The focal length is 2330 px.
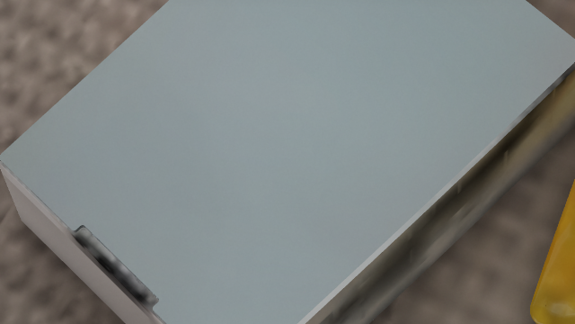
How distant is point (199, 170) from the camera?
594mm

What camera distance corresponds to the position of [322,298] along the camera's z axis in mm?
578

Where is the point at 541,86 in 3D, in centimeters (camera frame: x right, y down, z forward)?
(6.5, -1.9, 59.9)

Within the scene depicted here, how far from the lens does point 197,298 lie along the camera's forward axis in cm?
58.0

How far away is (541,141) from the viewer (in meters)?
0.62

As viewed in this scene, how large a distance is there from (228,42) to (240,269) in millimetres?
64

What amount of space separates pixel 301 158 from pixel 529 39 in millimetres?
68

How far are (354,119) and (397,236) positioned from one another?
3.5 cm

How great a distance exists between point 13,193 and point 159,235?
5.0 centimetres

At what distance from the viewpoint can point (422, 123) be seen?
1.956 feet

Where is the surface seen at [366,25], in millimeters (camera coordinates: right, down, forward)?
(21, -36, 609)

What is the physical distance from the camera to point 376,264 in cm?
58.5

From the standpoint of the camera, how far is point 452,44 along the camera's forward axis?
1.986 ft

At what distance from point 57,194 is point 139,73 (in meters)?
0.04

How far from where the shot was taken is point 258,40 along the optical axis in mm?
609

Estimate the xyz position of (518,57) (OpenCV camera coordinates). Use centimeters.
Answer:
(6.0, -2.7, 60.3)

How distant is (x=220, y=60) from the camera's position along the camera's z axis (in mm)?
607

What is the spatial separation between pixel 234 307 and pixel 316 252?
0.99 inches
